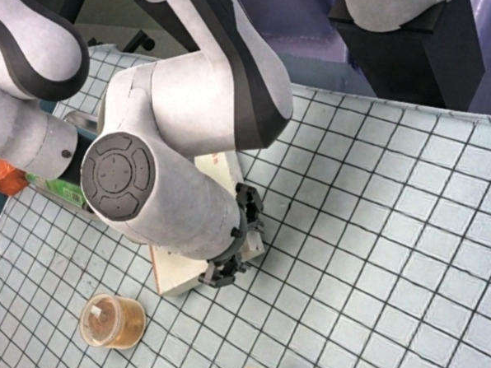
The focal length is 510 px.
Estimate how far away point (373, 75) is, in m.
0.901
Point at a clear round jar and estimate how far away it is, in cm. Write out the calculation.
Location: (124, 338)
Opposite edges: (122, 348), (132, 298)
Apparent size = √((132 - 122)² + (348 - 298)²) = 51 px
Physical size ≈ 7.9 cm
Distance = focal length · physical size / apparent size = 510 · 7.9 / 51 = 79.0 cm
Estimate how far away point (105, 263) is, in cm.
89.5
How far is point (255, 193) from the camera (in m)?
0.638
